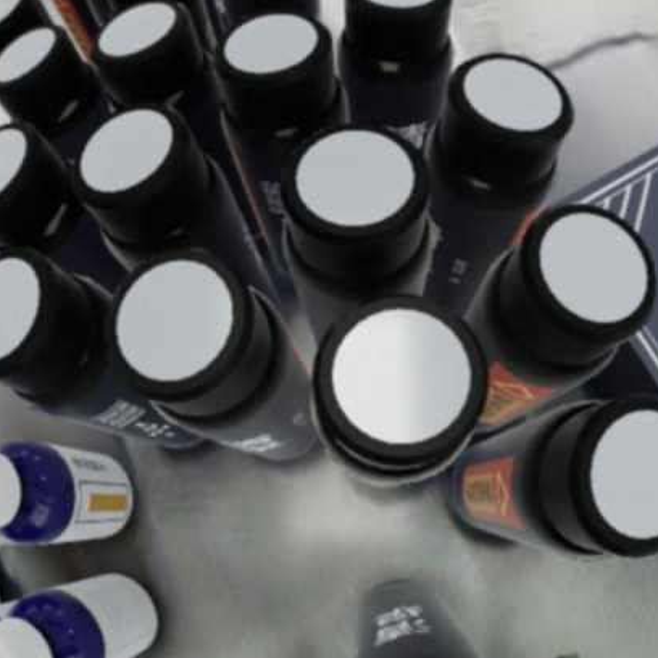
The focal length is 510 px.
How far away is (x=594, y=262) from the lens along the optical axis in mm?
79

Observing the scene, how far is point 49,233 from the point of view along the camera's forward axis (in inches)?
4.37

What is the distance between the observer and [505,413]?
13.3 cm

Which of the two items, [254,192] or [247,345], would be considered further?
[254,192]

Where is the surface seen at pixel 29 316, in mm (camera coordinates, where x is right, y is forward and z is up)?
(-56, 85, 2)

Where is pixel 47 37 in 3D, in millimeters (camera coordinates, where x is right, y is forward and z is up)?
(-80, 111, 80)

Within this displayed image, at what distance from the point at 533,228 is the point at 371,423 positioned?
44mm

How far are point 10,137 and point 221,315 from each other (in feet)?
0.25

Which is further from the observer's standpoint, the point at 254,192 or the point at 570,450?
the point at 254,192

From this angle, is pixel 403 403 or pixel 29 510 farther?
pixel 29 510

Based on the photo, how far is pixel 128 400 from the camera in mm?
118

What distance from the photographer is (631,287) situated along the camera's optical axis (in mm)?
77

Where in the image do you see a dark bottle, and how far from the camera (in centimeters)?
(386,642), 9.7 centimeters

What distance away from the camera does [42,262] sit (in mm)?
89

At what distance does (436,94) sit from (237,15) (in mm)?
71

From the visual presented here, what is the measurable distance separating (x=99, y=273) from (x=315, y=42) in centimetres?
8.4

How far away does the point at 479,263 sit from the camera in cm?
13.4

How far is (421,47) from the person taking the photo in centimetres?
11.2
